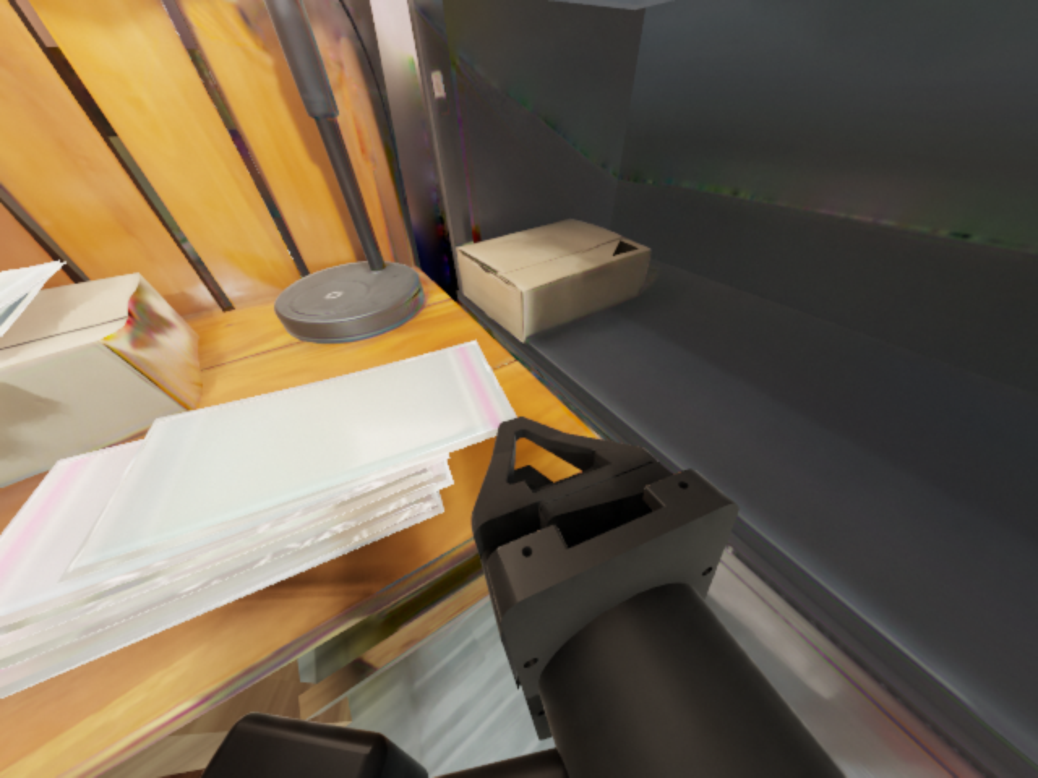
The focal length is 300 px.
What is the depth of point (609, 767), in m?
0.062
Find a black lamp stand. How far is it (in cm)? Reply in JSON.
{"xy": [321, 312], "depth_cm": 32.0}
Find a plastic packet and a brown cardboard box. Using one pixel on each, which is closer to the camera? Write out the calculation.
Plastic packet: pixel (185, 482), depth ≈ 15.6 cm
Brown cardboard box: pixel (549, 277), depth ≈ 32.3 cm
Depths: 15.6 < 32.3
Answer: plastic packet
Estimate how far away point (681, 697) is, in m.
0.064
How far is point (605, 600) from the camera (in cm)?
7.6
